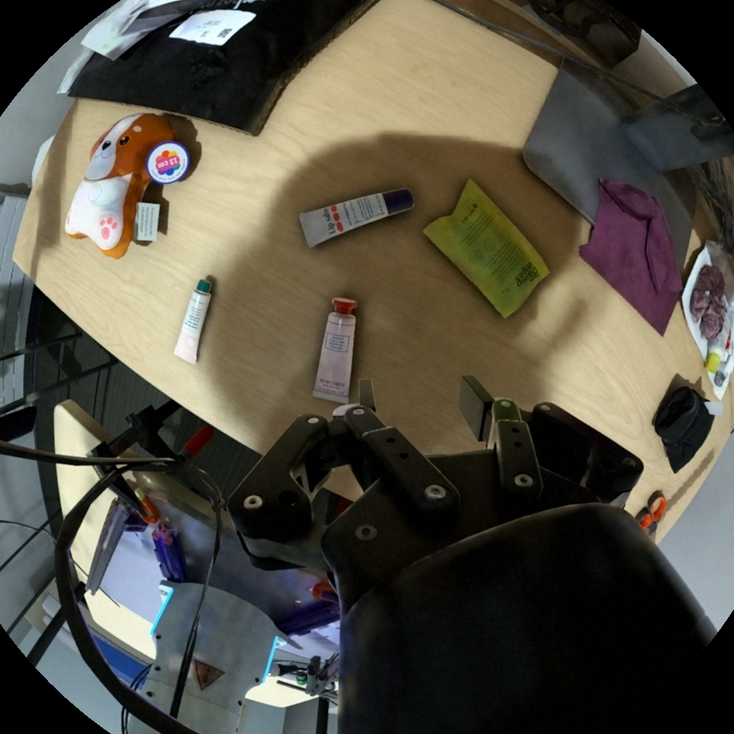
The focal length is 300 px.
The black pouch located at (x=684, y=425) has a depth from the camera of 22.6 cm.
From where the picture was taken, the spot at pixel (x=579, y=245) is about 21.4 cm away.
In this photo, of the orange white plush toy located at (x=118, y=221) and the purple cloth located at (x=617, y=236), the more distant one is the purple cloth.
